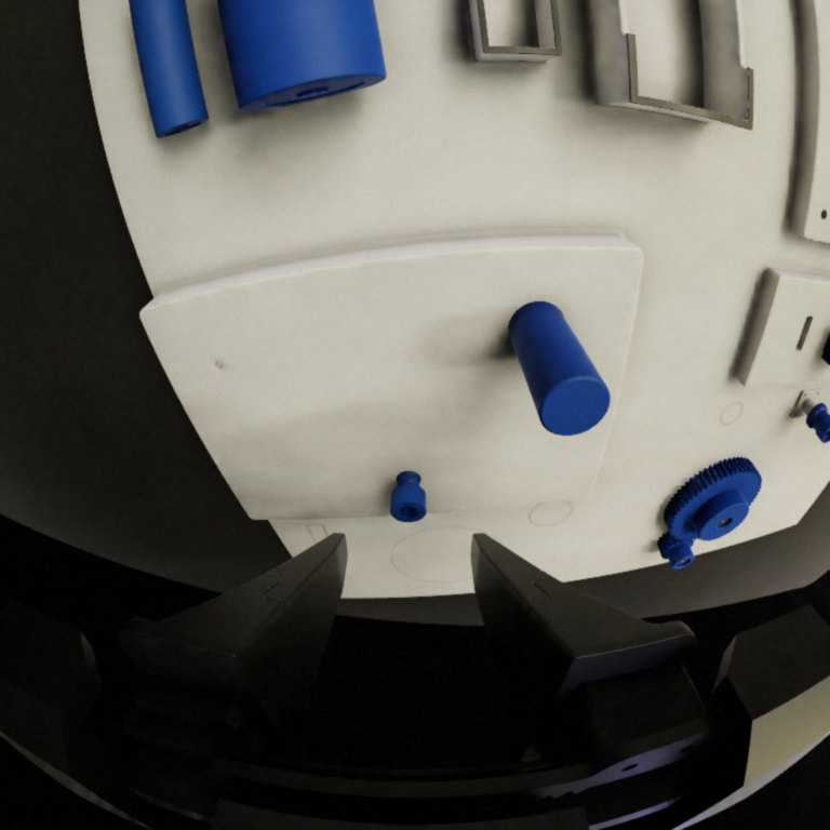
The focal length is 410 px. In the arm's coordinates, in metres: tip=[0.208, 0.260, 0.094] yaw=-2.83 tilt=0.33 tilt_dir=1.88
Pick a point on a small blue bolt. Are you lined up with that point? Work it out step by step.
Small blue bolt: pixel (407, 491)
Where the gripper would land: (409, 504)
Error right in the picture ~ -0.001 m
Error up in the picture ~ 0.008 m
Picture right, in the arm's axes = (cos(yaw), sin(yaw)) = (cos(-2.83), sin(-2.83)) = (-0.952, -0.307)
Picture up, in the arm's axes = (-sin(yaw), cos(yaw)) = (0.307, -0.952)
Move = error right * picture right + error up * picture up = -0.001 * (-0.952, -0.307) + 0.008 * (0.307, -0.952) = (0.003, -0.007) m
New position = tip + move = (0.208, 0.260) + (0.003, -0.007) = (0.211, 0.253) m
Length of the move = sqrt(0.003**2 + (-0.007)**2) = 0.008 m
Lined up (within 0.02 m)? 0.008 < 0.02, so yes
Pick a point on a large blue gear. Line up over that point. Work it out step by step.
Large blue gear: pixel (715, 503)
Where the gripper would land: (409, 504)
Error right in the picture ~ 0.157 m
Error up in the picture ~ -0.027 m
Picture right, in the arm's axes = (cos(yaw), sin(yaw)) = (cos(-2.83), sin(-2.83)) = (-0.952, -0.307)
Picture up, in the arm's axes = (-sin(yaw), cos(yaw)) = (0.307, -0.952)
Move = error right * picture right + error up * picture up = 0.157 * (-0.952, -0.307) + (-0.027) * (0.307, -0.952) = (-0.158, -0.022) m
New position = tip + move = (0.208, 0.260) + (-0.158, -0.022) = (0.050, 0.238) m
Length of the move = sqrt((-0.158)**2 + (-0.022)**2) = 0.160 m
Lined up to begin with (within 0.02 m)? 0.160 >= 0.02, so no
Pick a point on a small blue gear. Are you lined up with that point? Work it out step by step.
Small blue gear: pixel (674, 550)
Where the gripper would land: (409, 504)
Error right in the picture ~ 0.156 m
Error up in the picture ~ -0.073 m
Picture right, in the arm's axes = (cos(yaw), sin(yaw)) = (cos(-2.83), sin(-2.83)) = (-0.952, -0.307)
Picture up, in the arm's axes = (-sin(yaw), cos(yaw)) = (0.307, -0.952)
Move = error right * picture right + error up * picture up = 0.156 * (-0.952, -0.307) + (-0.073) * (0.307, -0.952) = (-0.171, 0.022) m
New position = tip + move = (0.208, 0.260) + (-0.171, 0.022) = (0.037, 0.282) m
Length of the move = sqrt((-0.171)**2 + 0.022**2) = 0.172 m
Lined up (within 0.02 m)? 0.172 >= 0.02, so no
